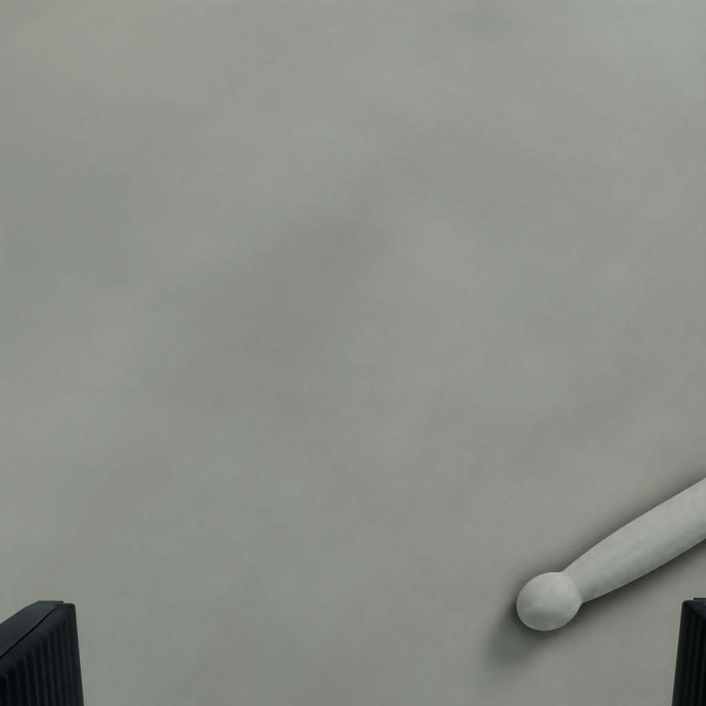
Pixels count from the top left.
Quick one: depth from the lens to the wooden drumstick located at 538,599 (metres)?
0.185 metres.
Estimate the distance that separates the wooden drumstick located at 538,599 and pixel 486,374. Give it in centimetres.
7.3 centimetres.
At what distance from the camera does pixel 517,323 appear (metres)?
0.230 metres.
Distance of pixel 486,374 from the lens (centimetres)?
22.3 centimetres.
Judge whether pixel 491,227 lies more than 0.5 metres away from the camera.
No.
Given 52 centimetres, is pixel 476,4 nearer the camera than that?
Yes.
